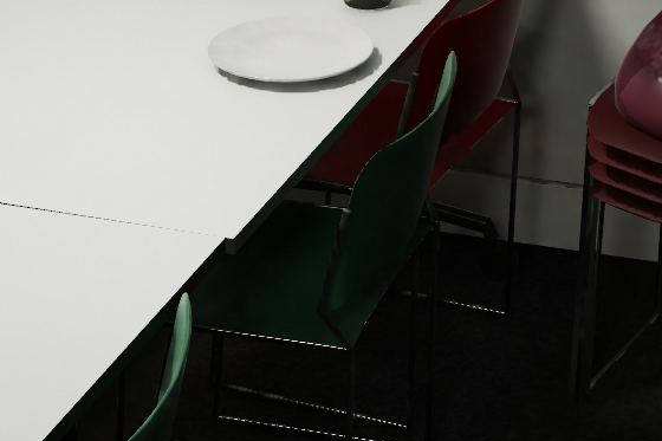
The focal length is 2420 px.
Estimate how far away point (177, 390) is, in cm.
293.6
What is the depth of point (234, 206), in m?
3.387
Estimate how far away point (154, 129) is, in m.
3.621
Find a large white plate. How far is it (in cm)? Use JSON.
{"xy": [328, 44], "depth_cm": 388.7}
